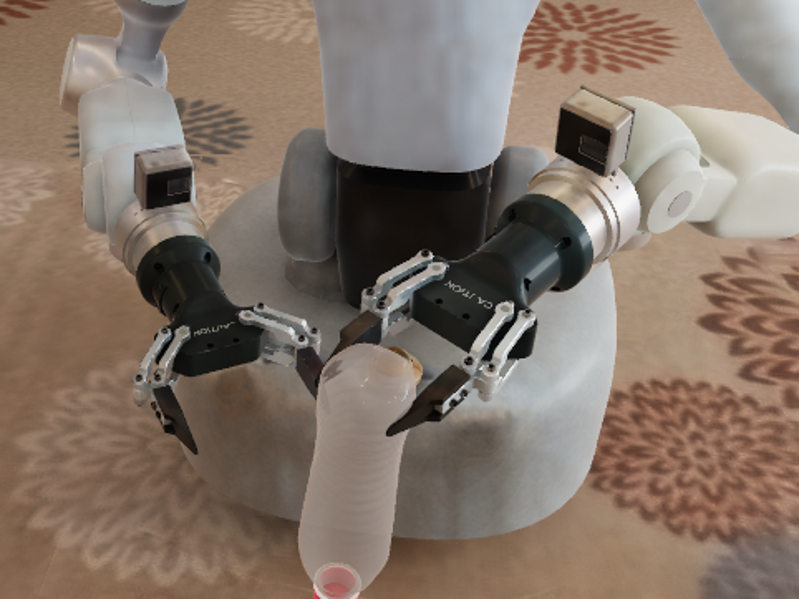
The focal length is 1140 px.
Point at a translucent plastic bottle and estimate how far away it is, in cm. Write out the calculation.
Location: (338, 523)
Opposite edges: (311, 467), (397, 481)
Apparent span = √((397 - 311)² + (481 - 467)²) = 87 px
Actual span ≈ 5.3 cm
Depth = focal length × actual span / apparent span = 1140 × 5.3 / 87 = 69.4 cm
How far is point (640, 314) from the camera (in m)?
1.73
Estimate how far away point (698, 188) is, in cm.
79.5
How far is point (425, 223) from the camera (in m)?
1.13
